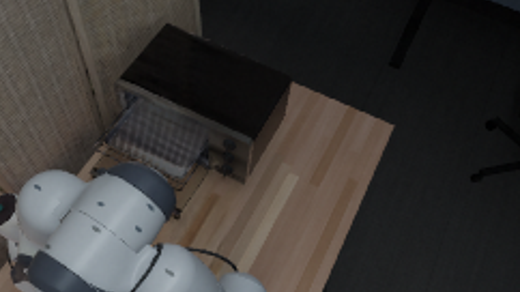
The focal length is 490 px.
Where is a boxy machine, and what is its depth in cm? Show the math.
Pixel: (203, 112)
Opposite edges: (113, 87), (258, 161)
Span in pixels = sqrt((258 - 113)^2 + (161 - 87)^2) = 163 px
Actual span: about 43.3 cm
Distance from the camera = focal length * actual span / span in pixels = 490 * 43.3 / 163 = 130.2 cm
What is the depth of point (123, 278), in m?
0.613
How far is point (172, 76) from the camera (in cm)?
131.1
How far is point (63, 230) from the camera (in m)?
0.600
